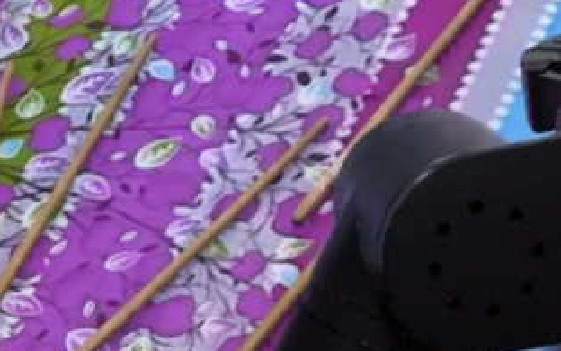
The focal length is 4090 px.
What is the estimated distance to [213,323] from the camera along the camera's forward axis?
1.958m

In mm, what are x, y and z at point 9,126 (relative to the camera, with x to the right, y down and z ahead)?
(-137, -25, 2070)

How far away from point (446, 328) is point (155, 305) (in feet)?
1.606

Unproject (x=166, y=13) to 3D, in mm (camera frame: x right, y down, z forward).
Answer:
(-59, -83, 2099)

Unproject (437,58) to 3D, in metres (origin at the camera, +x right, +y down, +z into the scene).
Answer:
(0.079, -0.058, 2.041)

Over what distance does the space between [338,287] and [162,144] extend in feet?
1.663

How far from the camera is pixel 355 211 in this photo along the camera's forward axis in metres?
1.550

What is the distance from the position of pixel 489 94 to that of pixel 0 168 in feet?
0.817

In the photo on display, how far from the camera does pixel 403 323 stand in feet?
4.908

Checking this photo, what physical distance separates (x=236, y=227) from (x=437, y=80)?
12.9cm

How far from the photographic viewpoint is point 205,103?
205.3 centimetres

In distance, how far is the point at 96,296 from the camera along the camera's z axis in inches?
78.13

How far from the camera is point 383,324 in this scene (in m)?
1.534

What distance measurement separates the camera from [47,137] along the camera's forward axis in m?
2.060

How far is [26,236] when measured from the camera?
6.595 feet

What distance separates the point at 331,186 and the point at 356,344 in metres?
0.462

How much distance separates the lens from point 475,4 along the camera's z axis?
6.731 ft
